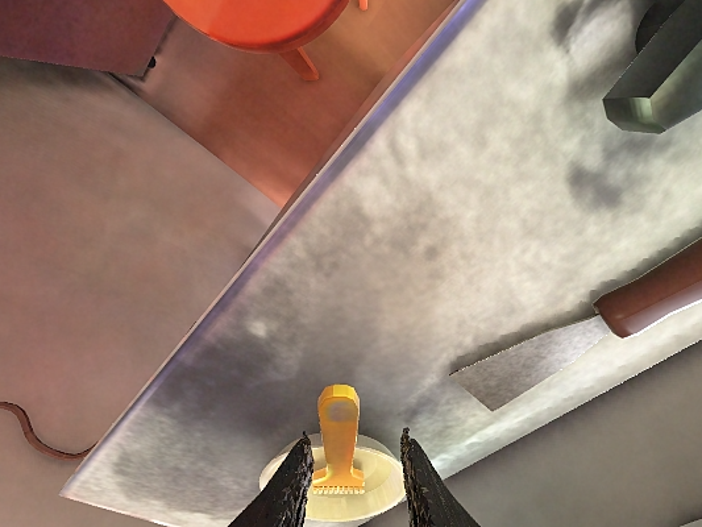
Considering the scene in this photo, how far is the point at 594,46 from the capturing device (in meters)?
0.079

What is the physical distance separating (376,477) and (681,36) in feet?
0.742

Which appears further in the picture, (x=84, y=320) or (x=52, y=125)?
(x=52, y=125)

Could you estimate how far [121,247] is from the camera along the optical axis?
0.419m

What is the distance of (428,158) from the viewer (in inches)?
3.73

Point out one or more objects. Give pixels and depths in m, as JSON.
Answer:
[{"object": "yellow brush", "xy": [333, 426], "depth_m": 0.118}, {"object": "reddish cord", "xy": [29, 430], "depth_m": 0.227}]

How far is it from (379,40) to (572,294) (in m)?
0.804

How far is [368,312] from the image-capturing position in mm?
125

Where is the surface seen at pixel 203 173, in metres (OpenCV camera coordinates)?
(-0.354, -0.218, 0.722)

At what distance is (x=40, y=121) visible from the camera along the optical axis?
0.478m

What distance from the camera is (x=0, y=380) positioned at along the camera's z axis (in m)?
0.257

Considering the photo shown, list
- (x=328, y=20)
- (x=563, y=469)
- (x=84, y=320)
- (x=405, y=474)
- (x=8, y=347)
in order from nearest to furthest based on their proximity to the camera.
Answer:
(x=405, y=474) → (x=563, y=469) → (x=8, y=347) → (x=84, y=320) → (x=328, y=20)

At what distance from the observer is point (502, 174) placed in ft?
0.316

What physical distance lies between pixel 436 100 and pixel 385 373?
11.8 cm

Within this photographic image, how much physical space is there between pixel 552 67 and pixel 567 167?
0.031 m

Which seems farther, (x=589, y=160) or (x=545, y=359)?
(x=545, y=359)

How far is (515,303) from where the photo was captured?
12.2 centimetres

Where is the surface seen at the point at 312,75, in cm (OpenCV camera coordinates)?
(-8.7, -44.2, 69.2)
